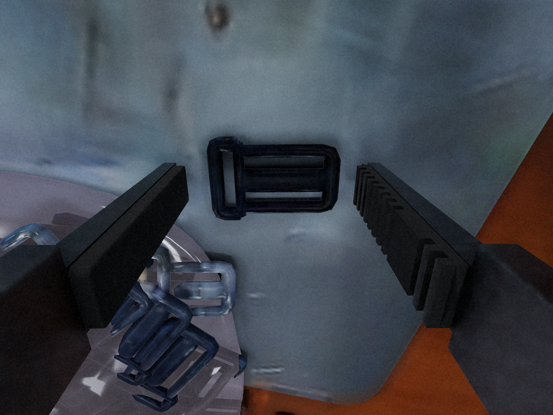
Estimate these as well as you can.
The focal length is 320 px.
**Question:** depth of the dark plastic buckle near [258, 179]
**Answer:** 105 millimetres.

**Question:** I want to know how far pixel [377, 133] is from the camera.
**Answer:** 104 millimetres.

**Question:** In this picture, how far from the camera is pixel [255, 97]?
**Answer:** 100 millimetres.

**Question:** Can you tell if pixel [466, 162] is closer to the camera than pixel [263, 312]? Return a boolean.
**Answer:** True

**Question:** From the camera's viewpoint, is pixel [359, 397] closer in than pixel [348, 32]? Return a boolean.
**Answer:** False

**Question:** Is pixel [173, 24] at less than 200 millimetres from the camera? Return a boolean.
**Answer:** True

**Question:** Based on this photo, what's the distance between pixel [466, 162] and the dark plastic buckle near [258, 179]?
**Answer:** 71 millimetres.

